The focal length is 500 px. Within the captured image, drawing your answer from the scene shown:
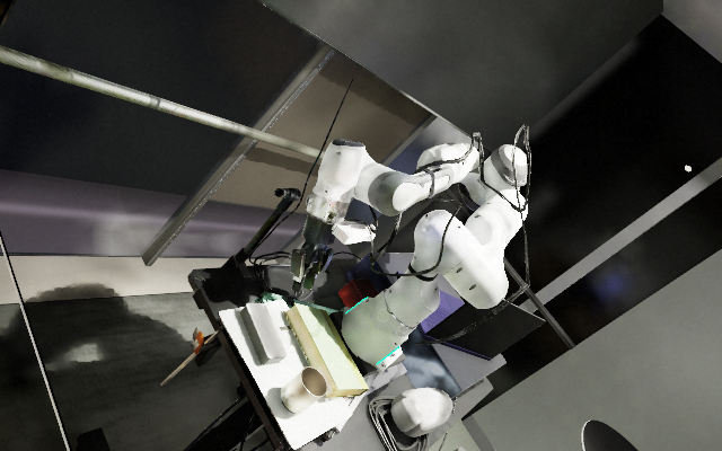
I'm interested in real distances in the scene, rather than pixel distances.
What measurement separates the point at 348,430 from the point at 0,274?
4.807 feet

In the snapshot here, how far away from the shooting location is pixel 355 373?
1131 mm

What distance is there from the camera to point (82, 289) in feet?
6.600

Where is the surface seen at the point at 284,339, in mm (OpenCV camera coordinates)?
(-163, 245, 1079)

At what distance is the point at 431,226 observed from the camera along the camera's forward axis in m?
1.106

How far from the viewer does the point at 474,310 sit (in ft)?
4.495

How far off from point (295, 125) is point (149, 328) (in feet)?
3.447

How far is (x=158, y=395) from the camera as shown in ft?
6.355

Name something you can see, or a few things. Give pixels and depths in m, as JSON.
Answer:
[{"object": "green book", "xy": [324, 355], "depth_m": 1.064}, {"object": "metal cylindrical container", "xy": [297, 399], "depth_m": 0.933}, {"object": "grey rectangular block", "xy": [261, 324], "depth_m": 1.017}, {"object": "white rounded block", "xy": [410, 415], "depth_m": 1.204}, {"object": "cable coil", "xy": [387, 445], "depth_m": 1.165}, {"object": "small white board", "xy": [333, 412], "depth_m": 1.034}]

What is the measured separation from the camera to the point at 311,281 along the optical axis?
3.884 feet

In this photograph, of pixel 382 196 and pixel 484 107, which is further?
pixel 484 107

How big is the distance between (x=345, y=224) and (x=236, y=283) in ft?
0.982

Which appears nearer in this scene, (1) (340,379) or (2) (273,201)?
(1) (340,379)

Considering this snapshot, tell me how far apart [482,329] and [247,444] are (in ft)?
3.894

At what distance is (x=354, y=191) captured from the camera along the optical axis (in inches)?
45.08

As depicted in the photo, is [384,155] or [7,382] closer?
[7,382]

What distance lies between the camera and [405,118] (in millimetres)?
2582

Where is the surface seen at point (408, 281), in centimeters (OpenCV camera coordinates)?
(11.0, 12.8, 115.2)
